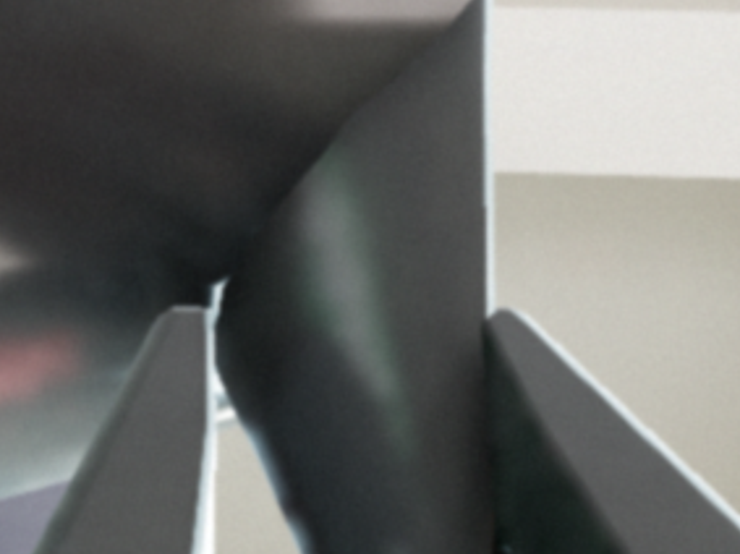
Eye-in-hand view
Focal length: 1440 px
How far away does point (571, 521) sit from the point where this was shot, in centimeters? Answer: It's about 7.0 cm away.
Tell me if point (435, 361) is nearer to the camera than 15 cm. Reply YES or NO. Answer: YES.
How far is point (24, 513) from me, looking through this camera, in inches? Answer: 9.3 in, roughly.
